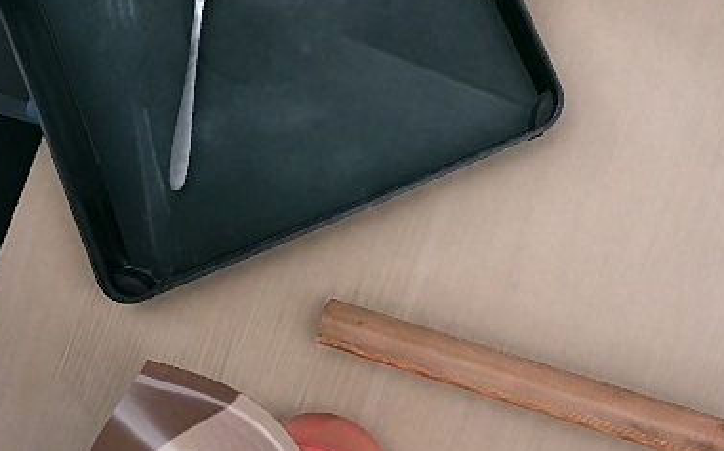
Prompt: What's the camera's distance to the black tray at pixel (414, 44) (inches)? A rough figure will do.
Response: 24 in

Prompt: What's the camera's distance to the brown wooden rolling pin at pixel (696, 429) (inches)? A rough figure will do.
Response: 22 in

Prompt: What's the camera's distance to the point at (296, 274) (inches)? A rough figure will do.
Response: 24 in

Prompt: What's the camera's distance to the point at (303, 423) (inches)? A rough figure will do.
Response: 22 in

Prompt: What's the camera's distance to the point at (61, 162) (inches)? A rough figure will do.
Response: 23 in

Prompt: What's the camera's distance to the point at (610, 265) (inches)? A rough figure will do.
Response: 23 in

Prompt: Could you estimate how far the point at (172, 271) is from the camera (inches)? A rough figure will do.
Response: 24 in

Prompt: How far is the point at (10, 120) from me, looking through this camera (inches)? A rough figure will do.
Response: 32 in

